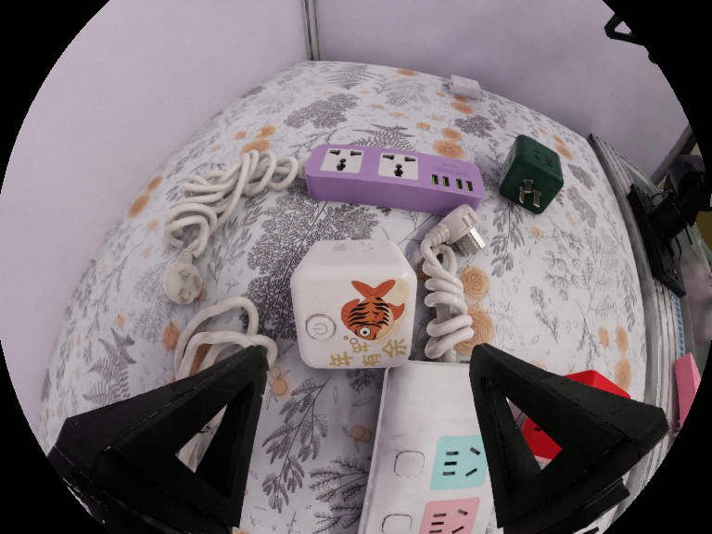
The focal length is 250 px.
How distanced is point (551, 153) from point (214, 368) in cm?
31.5

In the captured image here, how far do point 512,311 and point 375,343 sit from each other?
13.0cm

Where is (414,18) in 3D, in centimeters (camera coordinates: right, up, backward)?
(12.7, 53.9, -33.9)

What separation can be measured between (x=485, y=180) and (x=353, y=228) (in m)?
0.162

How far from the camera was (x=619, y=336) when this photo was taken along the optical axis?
0.496ft

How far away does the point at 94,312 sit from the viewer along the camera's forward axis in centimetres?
16.9

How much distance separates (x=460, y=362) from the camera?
15.7 centimetres

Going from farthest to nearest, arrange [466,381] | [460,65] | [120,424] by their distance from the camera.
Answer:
[460,65] > [466,381] > [120,424]

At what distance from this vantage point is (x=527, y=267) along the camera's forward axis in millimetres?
191

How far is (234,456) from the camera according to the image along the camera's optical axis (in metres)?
0.061

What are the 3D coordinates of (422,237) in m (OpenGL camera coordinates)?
(0.056, 0.025, -0.205)

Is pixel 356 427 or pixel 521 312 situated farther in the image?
pixel 521 312

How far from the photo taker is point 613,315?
163mm

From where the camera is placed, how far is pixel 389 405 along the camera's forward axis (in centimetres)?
12.0

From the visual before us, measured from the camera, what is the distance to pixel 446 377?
12.6 cm

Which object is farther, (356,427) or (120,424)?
(356,427)

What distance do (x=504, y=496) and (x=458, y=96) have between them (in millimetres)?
502
